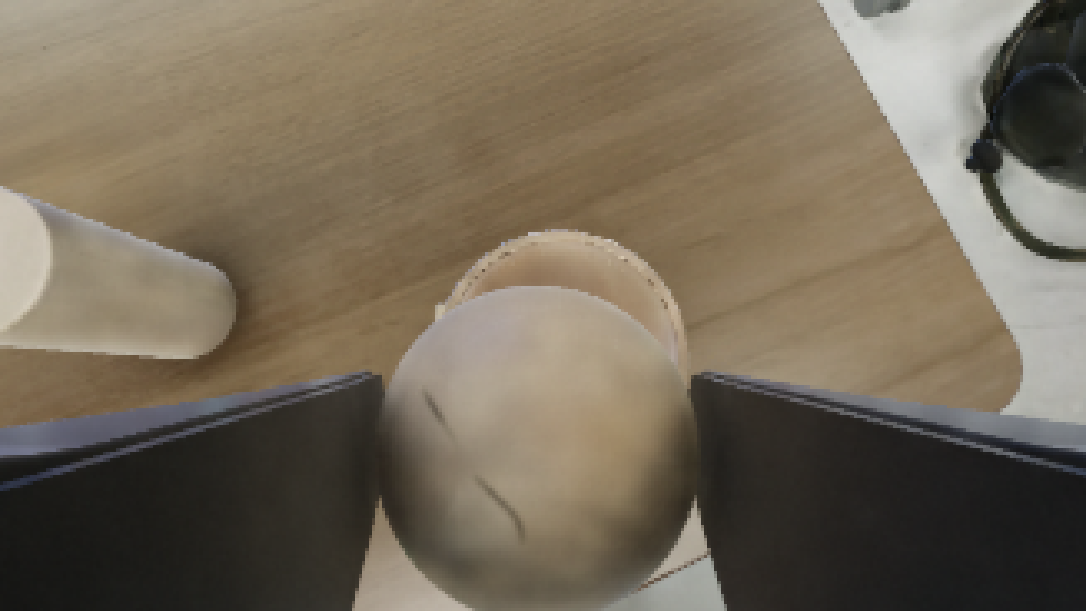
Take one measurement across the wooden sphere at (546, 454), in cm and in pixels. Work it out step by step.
Real size ≈ 3.8 cm
Edge pixels: (375, 454), (699, 454)
Size in pixels = 699 − 375 = 324 px
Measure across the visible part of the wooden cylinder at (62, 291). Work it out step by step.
Real size ≈ 2.8 cm
Edge pixels: (58, 348), (69, 212)
Size in pixels = √((69 − 58)² + (348 − 212)²) = 136 px
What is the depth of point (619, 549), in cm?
7.9
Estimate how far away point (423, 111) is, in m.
0.236
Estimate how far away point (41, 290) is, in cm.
13.5
